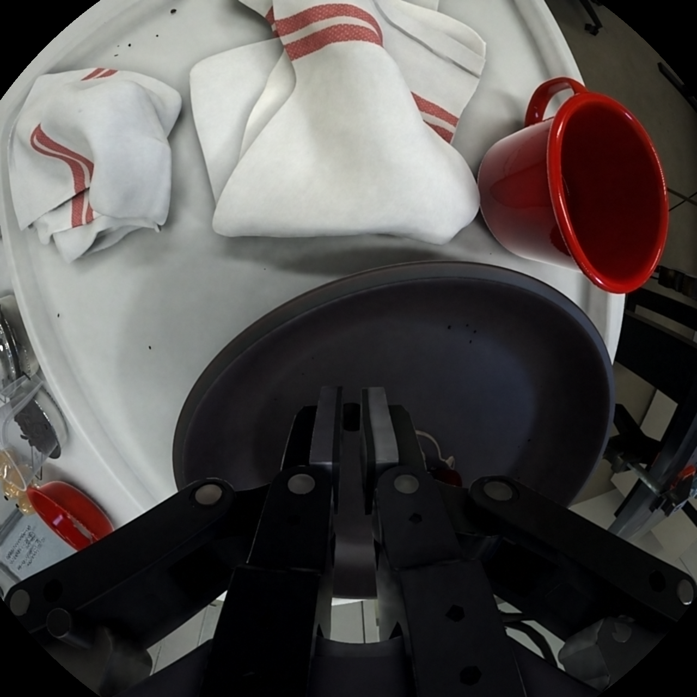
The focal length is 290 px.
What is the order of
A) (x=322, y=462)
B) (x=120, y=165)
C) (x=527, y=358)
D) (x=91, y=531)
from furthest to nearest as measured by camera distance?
1. (x=91, y=531)
2. (x=527, y=358)
3. (x=120, y=165)
4. (x=322, y=462)

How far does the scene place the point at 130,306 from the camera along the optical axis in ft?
0.528

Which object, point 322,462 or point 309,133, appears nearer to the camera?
point 322,462

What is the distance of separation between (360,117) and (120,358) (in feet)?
0.711

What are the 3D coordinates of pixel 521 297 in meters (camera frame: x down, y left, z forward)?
(-0.026, -0.086, 0.128)

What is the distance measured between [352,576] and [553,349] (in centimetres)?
27.5

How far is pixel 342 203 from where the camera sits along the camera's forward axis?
0.109 m

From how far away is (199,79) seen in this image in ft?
0.321

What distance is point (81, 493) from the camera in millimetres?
237

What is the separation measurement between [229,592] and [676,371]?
462 millimetres

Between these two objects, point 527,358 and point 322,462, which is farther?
point 527,358

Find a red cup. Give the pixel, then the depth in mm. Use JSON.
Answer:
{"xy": [598, 157], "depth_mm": 98}

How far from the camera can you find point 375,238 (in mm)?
155

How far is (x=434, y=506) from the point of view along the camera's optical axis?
0.047m

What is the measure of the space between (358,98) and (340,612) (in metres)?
1.611

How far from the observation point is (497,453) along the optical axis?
0.217 metres

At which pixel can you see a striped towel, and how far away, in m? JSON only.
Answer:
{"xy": [315, 161], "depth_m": 0.109}

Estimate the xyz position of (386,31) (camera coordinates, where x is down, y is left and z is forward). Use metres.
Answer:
(-0.175, -0.021, 0.094)

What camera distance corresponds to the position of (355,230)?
0.114 meters
